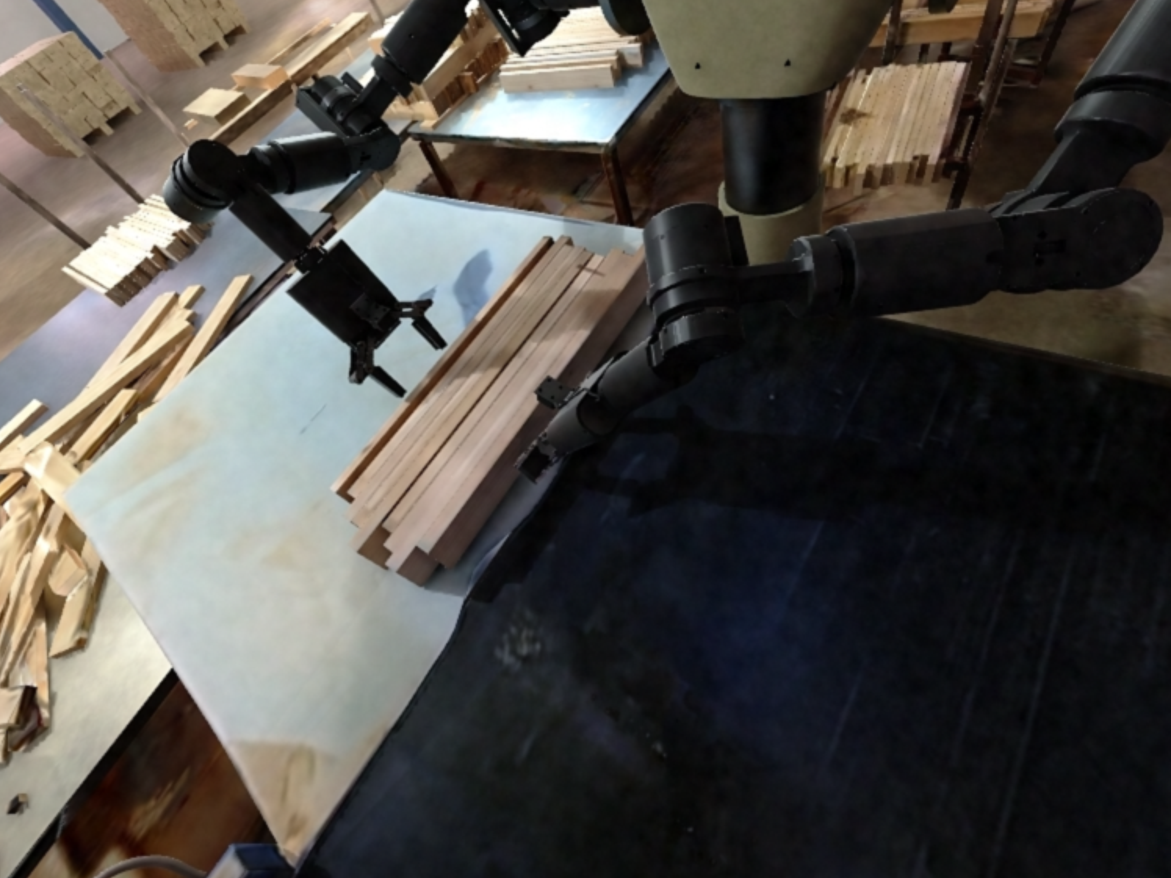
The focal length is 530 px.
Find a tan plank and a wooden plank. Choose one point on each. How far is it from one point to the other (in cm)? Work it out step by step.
Tan plank: at (414, 396), depth ~ 73.6 cm
Wooden plank: at (551, 334), depth ~ 72.7 cm
Offset in the image plane ~ 21.0 cm
Depth offset = 73.6 - 72.7 = 0.9 cm
Distance = sqrt(offset in the image plane**2 + depth offset**2) = sqrt(21.0**2 + 0.9**2) = 21.0 cm
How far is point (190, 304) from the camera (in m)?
1.752
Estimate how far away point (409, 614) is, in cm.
63.3
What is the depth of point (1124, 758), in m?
0.397
